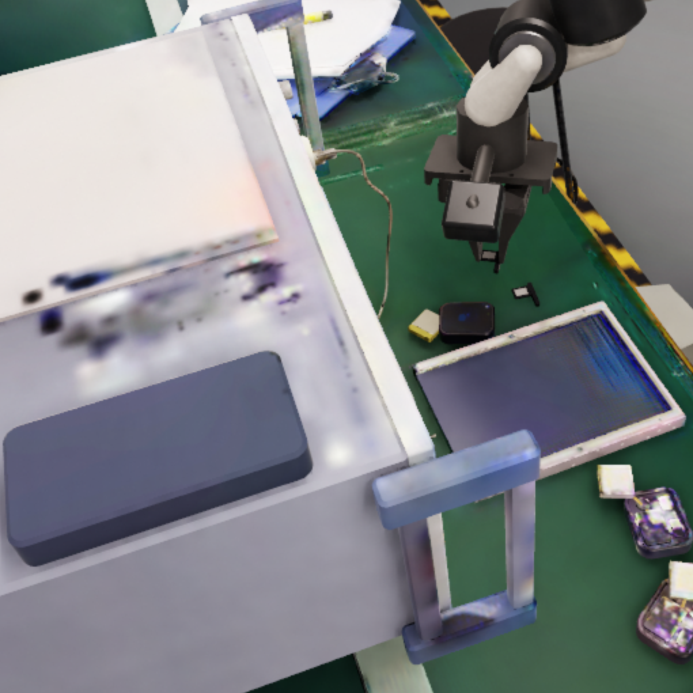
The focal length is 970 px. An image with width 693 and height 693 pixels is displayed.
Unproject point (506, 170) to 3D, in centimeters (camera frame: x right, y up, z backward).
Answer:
(12.7, 14.0, -75.8)

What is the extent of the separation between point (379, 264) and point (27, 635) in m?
0.54

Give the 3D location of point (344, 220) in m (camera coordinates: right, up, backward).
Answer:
(-0.002, 0.126, -0.967)

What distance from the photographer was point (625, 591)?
0.67 m

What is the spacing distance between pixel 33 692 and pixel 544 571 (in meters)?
0.36

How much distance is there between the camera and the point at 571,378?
2.589 feet

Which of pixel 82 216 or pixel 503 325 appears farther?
pixel 503 325

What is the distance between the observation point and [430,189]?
98.2cm

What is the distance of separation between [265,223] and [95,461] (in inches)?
6.89

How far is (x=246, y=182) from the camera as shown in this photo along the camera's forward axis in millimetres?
571

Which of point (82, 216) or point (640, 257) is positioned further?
point (640, 257)

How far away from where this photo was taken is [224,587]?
0.47m

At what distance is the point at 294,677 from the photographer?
67.7cm

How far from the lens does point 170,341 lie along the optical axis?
0.50 m

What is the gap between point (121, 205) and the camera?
0.57m

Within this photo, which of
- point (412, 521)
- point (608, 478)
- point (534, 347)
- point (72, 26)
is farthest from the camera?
point (72, 26)

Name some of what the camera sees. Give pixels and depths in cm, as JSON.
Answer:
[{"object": "dark box", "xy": [129, 436], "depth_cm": 43.9}, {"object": "dark blue board", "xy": [480, 386], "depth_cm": 79.6}, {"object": "dark electronic module", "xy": [677, 612], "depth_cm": 64.8}]

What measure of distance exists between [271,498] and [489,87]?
0.40 m
